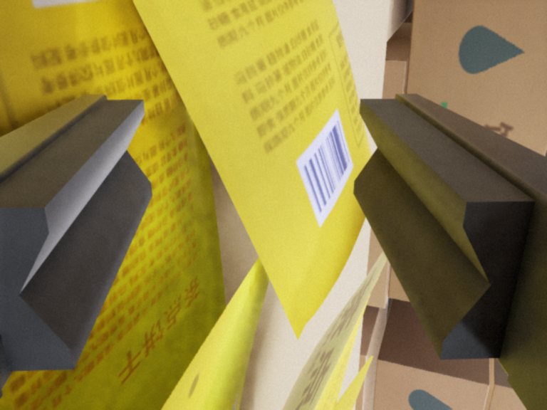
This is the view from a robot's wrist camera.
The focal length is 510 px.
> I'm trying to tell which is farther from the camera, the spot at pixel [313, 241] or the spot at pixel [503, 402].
Looking at the spot at pixel [313, 241] and the spot at pixel [503, 402], the one further back is the spot at pixel [503, 402].
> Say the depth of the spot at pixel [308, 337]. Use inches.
The distance between the lens and the spot at pixel [308, 337] is 17.7 inches.
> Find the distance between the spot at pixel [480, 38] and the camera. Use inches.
The range from the camera to the spot at pixel [480, 38] is 28.5 inches.
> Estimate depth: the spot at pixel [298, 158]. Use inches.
The spot at pixel [298, 158] lies at roughly 6.1 inches from the camera.
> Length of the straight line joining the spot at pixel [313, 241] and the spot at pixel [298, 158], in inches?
The vector from the spot at pixel [313, 241] to the spot at pixel [298, 158] has a length of 1.0 inches.
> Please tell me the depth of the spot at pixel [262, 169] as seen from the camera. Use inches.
Relative to the camera, the spot at pixel [262, 169] sits at a depth of 5.6 inches.
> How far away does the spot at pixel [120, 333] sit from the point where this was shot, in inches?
The depth of the spot at pixel [120, 333] is 5.7 inches.
